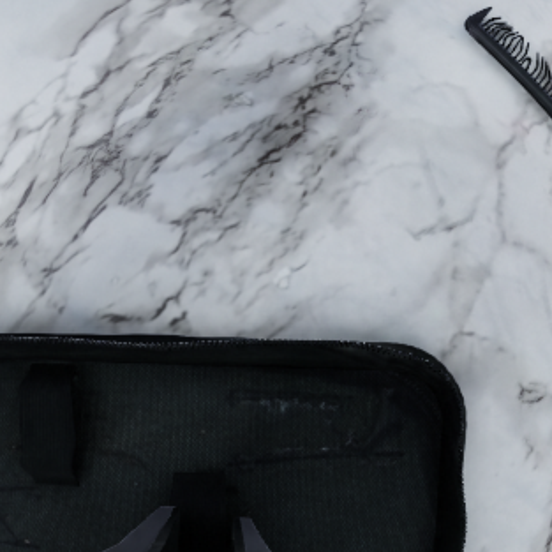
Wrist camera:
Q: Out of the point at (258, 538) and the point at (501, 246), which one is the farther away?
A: the point at (501, 246)
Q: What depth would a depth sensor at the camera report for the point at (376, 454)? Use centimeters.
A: approx. 15.2 centimetres
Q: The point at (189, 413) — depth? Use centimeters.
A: approx. 15.0 centimetres
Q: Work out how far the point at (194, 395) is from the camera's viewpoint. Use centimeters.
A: approx. 15.2 centimetres
